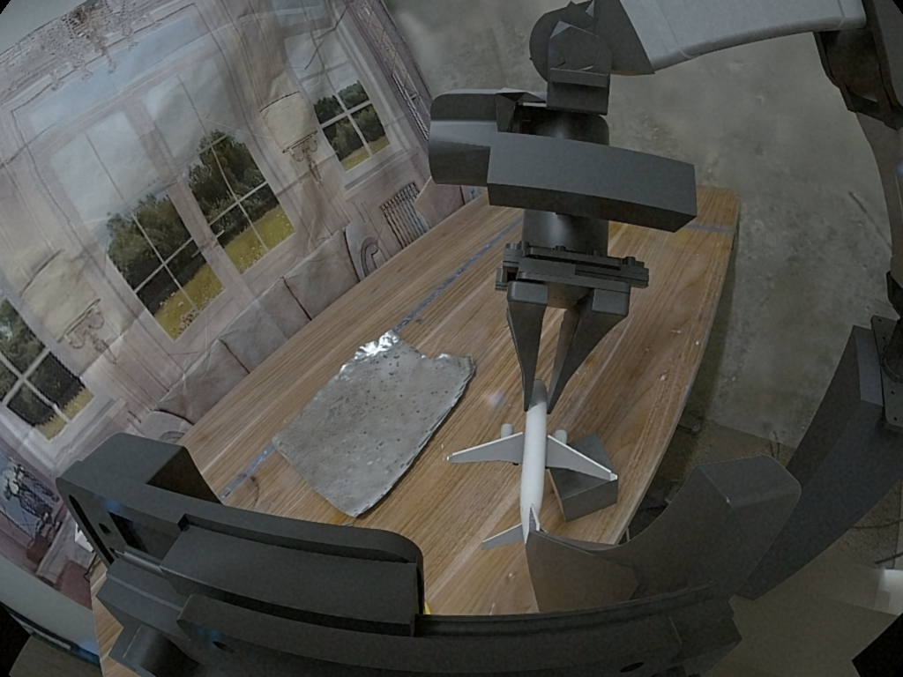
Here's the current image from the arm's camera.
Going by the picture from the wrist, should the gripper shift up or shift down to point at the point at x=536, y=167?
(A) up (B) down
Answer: A
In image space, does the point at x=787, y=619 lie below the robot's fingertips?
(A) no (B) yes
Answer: B
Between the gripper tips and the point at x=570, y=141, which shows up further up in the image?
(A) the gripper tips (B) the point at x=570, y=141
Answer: B
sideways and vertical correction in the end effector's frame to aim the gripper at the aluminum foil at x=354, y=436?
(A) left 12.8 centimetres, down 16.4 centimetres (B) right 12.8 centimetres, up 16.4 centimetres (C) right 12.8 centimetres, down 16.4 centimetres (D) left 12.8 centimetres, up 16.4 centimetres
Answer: A
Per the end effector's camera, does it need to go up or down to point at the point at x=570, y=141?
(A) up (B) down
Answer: A
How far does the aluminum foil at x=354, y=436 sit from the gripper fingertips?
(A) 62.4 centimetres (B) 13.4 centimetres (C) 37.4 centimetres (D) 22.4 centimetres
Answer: C
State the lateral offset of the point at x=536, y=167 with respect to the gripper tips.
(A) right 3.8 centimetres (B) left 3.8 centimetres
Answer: A
